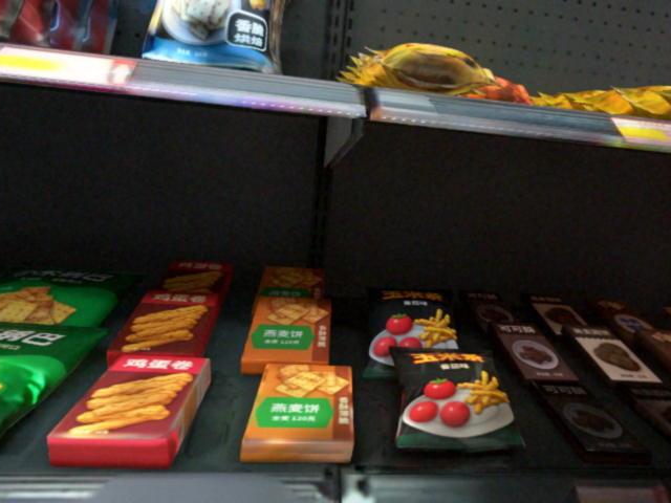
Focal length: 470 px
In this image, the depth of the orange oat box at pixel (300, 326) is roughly 59.6 cm.
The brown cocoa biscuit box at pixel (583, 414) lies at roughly 49.6 cm from the camera.
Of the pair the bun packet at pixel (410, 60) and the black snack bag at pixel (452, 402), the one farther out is the black snack bag.
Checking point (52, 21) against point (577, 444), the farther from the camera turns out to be point (52, 21).
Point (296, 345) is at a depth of 56.2 cm.
